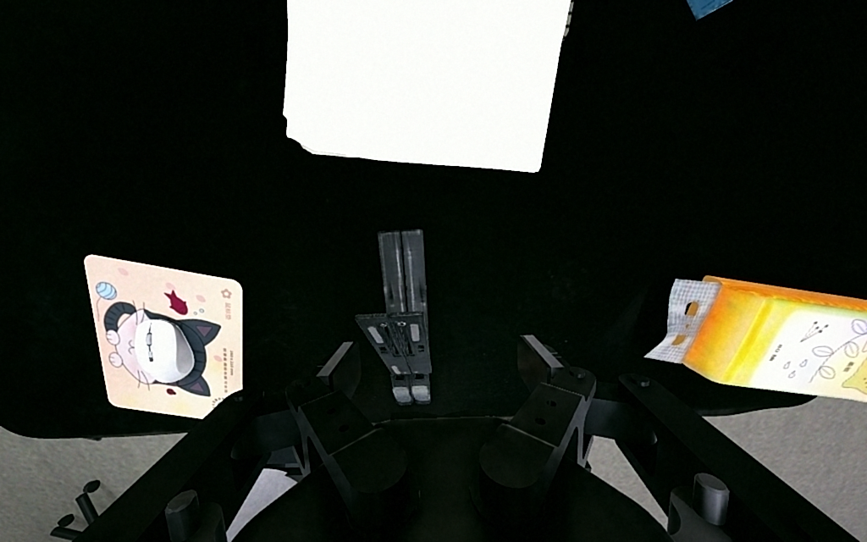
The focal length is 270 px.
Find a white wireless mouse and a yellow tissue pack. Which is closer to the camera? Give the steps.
White wireless mouse: pixel (164, 351), depth ≈ 38.0 cm
Yellow tissue pack: pixel (744, 353), depth ≈ 33.5 cm
Compare the depths: 33.5 < 38.0
Closer: yellow tissue pack
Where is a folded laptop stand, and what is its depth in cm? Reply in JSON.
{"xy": [413, 324], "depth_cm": 24.9}
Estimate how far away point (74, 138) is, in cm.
32.3
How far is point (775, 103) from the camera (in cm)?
32.4
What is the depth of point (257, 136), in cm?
32.6
